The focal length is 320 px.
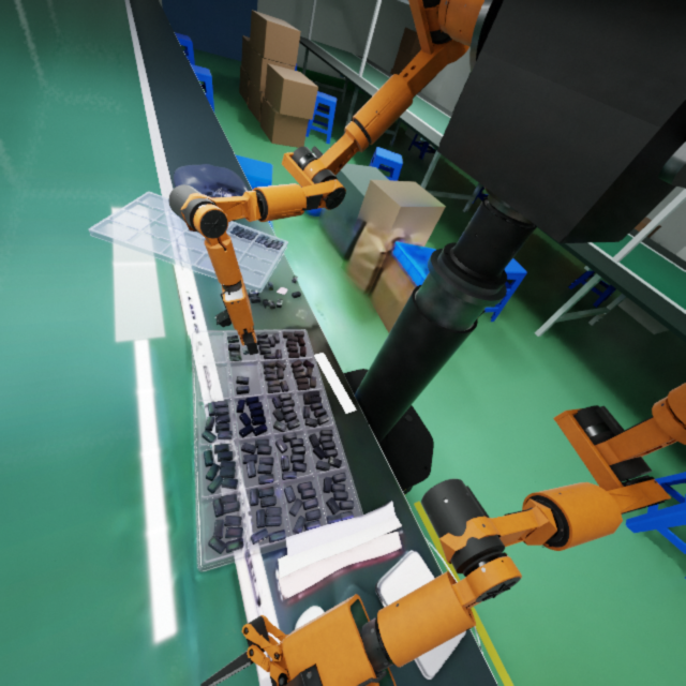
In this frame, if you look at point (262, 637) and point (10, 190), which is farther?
point (10, 190)

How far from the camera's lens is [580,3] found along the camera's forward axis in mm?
358

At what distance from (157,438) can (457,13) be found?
2.994 feet

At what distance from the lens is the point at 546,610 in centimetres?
127.9

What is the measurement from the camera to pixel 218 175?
1.307m

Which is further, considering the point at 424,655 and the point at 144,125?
the point at 144,125

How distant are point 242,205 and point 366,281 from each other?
1734 millimetres

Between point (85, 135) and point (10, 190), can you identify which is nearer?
point (10, 190)

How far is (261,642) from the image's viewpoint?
1.101 feet

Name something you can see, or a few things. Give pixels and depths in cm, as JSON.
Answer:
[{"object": "carton", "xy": [382, 229], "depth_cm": 201.0}, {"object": "white strip", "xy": [357, 526], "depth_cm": 60.1}, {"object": "compartment tray", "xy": [294, 482], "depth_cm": 62.4}]

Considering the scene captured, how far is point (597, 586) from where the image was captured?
55.08 inches

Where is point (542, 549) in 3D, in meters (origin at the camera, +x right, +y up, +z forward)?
(0.897, -0.925, 1.441)

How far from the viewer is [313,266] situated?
237.3 centimetres

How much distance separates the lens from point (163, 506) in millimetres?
544

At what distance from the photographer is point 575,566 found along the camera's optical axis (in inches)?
56.33

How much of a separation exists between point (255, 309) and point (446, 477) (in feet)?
4.016

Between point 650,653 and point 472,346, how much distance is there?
1.596 meters

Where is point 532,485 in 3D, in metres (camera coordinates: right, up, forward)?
(0.972, -0.729, 1.650)
